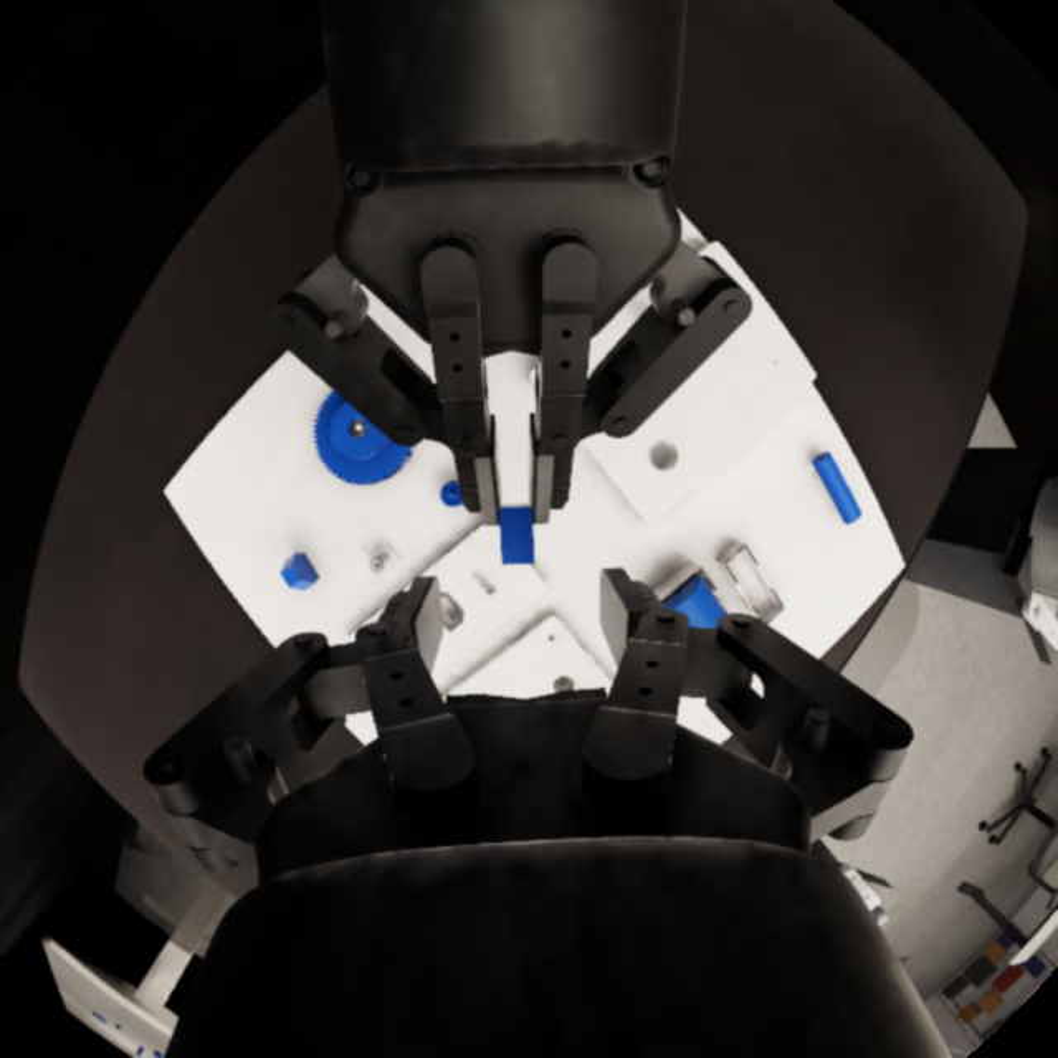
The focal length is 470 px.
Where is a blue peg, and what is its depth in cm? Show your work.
Pixel: (513, 519)
Endpoints: (515, 502), (518, 563)
Apparent size = √((518 - 515)² + (563 - 502)²) = 61 px
True size ≈ 2.2 cm
Distance from the camera = focal length · true size / apparent size = 470 · 2.2 / 61 = 17.0 cm
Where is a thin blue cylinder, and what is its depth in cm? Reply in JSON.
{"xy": [838, 486], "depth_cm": 25.8}
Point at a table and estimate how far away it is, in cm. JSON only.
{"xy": [197, 924], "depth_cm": 76.7}
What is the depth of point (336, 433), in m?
0.239
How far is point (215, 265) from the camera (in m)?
0.245
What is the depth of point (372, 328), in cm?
12.7
